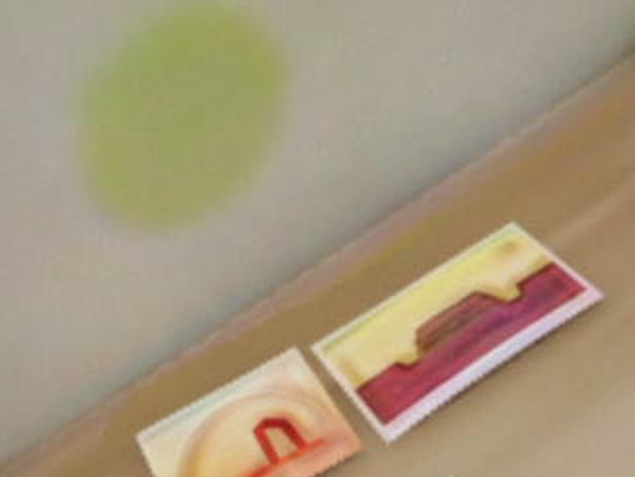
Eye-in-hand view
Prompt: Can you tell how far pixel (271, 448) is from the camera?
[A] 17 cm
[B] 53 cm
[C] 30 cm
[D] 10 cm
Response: [A] 17 cm

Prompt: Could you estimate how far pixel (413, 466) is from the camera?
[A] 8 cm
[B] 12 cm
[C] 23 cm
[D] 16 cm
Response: [D] 16 cm

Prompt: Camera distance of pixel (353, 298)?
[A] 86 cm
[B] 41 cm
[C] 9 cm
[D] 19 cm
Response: [D] 19 cm

